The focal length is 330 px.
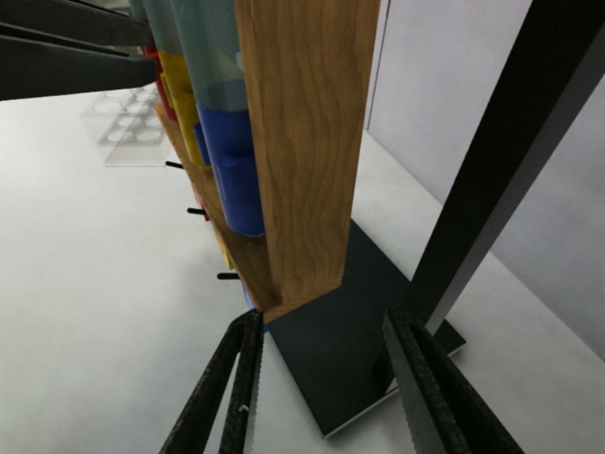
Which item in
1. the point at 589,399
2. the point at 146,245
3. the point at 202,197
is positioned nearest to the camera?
the point at 202,197

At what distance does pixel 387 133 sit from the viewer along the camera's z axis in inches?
17.99

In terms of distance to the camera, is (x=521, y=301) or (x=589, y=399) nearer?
(x=589, y=399)

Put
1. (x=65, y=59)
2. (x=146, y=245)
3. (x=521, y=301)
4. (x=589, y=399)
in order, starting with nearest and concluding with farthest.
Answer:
(x=65, y=59)
(x=589, y=399)
(x=521, y=301)
(x=146, y=245)

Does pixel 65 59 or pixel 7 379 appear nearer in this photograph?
pixel 65 59

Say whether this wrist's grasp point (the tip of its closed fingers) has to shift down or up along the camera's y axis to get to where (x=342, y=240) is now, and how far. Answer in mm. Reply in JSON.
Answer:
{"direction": "up", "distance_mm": 25}

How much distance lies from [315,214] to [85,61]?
0.337 ft

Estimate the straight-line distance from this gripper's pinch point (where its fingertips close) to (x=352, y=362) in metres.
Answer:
0.150

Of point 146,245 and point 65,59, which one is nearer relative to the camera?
point 65,59

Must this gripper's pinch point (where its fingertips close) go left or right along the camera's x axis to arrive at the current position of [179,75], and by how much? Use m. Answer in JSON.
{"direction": "left", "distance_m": 0.066}

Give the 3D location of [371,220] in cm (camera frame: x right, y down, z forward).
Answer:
(7.7, -0.7, 36.5)

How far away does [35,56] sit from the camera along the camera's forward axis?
0.375 ft

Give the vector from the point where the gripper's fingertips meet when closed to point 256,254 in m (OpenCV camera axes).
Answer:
(-0.030, -0.017, 0.052)

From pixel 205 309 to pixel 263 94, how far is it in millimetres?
246

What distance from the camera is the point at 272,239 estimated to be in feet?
0.381

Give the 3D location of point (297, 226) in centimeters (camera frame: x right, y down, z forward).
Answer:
(-0.2, 0.0, 11.4)

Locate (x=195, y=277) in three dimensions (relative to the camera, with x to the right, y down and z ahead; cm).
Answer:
(-10.1, 4.8, 31.0)

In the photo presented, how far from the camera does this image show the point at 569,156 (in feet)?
0.808

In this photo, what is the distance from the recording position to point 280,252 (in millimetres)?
119

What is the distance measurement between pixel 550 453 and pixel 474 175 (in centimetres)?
22.9

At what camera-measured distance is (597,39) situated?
6.8 centimetres

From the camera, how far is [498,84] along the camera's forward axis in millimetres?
87

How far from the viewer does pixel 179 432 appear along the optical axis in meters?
0.066

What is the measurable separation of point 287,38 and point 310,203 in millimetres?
51

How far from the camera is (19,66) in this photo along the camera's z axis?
0.375ft

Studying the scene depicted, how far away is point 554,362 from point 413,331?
0.238 meters
